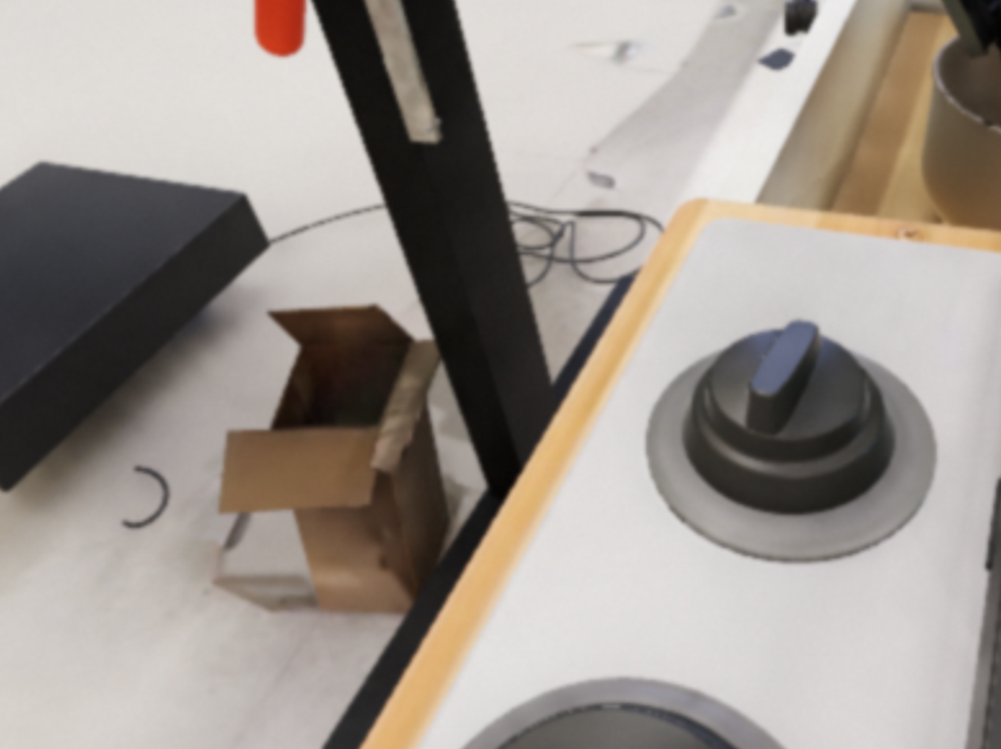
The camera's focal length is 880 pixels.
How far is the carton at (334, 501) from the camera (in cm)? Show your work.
Physical size ≈ 29.1 cm
Opposite edges: (334, 306), (334, 611)
Size in the image = 611 - 306 = 305 px
Depth = focal length × physical size / size in the image = 880 × 29.1 / 305 = 84.0 cm
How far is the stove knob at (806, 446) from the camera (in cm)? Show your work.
Physical size ≈ 3.2 cm
Opposite edges: (717, 357), (856, 496)
Size in the image = √((856 - 717)² + (496 - 357)²) = 197 px
Depth = focal length × physical size / size in the image = 880 × 3.2 / 197 = 14.3 cm
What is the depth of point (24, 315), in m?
1.016
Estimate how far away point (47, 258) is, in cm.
110.4
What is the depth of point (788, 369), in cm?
14.1
